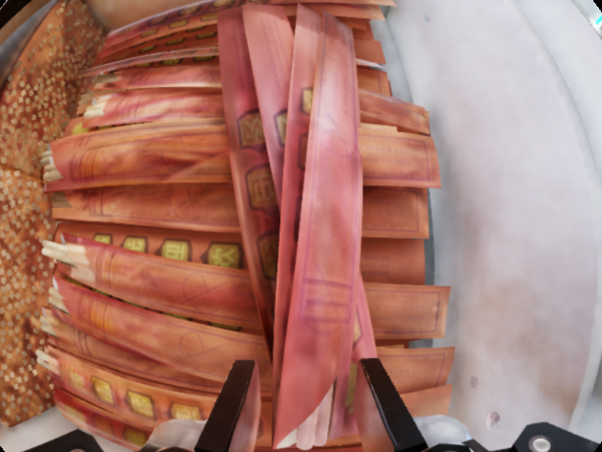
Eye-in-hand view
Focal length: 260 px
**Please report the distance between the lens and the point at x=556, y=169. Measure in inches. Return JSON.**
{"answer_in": 1.9}

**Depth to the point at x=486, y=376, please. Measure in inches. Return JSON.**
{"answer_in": 2.9}

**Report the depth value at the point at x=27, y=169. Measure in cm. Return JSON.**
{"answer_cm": 9.5}

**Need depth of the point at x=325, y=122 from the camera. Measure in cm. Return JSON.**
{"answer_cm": 9.2}

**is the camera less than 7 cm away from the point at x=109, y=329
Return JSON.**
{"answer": false}

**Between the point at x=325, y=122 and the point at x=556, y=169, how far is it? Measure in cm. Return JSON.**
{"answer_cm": 8.4}

